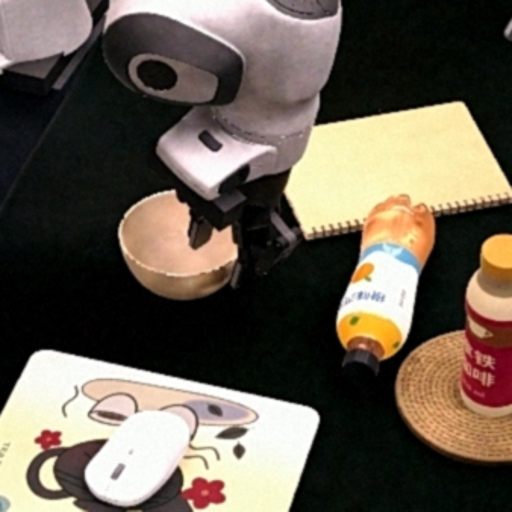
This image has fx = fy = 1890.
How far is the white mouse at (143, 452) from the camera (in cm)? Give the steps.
True span ≈ 9.6 cm
Opposite edges: (104, 501), (174, 415)
Apparent span = √((174 − 104)² + (501 − 415)²) = 111 px
Distance from the camera = focal length × true span / apparent span = 1890 × 9.6 / 111 = 163.5 cm
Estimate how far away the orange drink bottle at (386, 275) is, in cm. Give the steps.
True span ≈ 5.6 cm
Opposite edges: (356, 267), (416, 284)
Apparent span = √((416 − 356)² + (284 − 267)²) = 62 px
Distance from the camera = focal length × true span / apparent span = 1890 × 5.6 / 62 = 170.7 cm
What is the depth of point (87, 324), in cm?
170.2
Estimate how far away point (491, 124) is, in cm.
193.3
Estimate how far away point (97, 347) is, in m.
1.681
